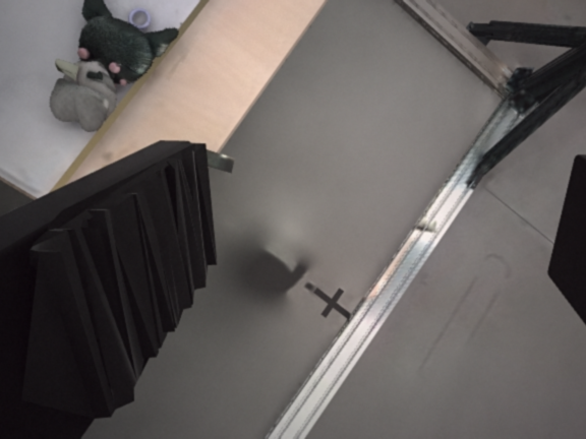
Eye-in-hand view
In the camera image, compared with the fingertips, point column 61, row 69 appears higher.
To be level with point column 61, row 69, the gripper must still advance 33 centimeters.
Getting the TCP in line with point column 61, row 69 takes 30 centimeters left and 0 centimeters up.
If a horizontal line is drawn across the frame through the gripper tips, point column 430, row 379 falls below it.
